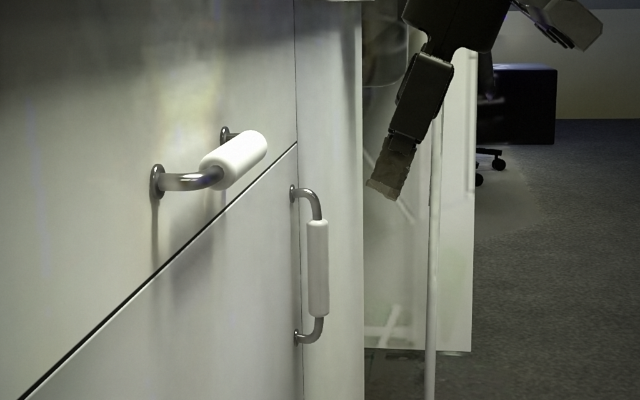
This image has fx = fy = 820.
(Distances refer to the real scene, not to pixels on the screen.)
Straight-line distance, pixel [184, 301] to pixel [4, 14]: 20 cm.
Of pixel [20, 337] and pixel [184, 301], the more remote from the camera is pixel [184, 301].
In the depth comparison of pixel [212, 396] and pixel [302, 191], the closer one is pixel [212, 396].
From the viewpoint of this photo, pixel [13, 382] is 25 cm away.
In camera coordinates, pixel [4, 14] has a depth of 24 cm.
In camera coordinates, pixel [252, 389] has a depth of 56 cm.
